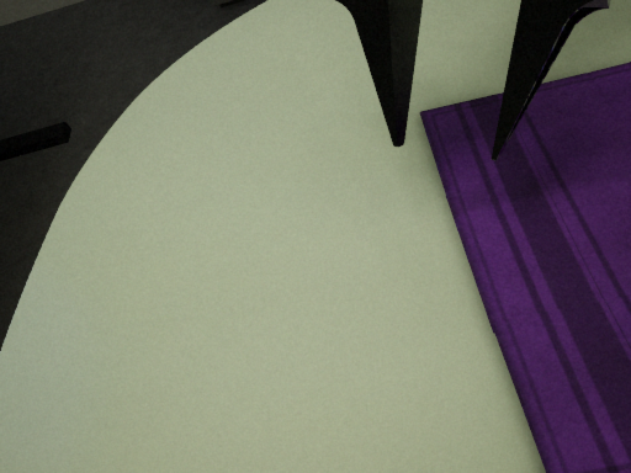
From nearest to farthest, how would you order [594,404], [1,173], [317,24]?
[594,404], [317,24], [1,173]

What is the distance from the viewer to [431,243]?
309 mm

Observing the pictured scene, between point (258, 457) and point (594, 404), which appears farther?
point (258, 457)

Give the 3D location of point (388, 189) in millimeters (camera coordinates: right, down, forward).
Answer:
(50, -32, 340)

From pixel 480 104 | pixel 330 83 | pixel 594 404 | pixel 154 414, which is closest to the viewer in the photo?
pixel 594 404

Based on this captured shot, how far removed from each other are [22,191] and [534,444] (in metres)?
1.76

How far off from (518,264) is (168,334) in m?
0.21

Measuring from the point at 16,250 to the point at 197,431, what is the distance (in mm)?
1457

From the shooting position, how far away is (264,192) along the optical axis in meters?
0.36

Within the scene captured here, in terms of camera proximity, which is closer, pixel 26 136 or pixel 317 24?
pixel 317 24

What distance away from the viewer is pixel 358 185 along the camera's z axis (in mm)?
348

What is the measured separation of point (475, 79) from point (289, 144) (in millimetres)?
150

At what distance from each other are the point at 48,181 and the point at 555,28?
172.2cm

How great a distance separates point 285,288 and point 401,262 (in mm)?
74

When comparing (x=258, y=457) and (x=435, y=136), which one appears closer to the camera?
(x=258, y=457)

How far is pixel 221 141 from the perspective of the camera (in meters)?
0.41

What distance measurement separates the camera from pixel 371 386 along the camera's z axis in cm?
26.8

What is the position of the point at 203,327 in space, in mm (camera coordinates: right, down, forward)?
(-69, 56, 312)

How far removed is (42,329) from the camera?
33.9 cm

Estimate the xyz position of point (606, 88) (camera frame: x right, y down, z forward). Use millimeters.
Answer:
(198, -101, 340)

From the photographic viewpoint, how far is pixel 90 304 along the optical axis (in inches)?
13.45

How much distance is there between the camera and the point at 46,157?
1705 mm

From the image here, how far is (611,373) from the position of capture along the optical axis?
240 millimetres
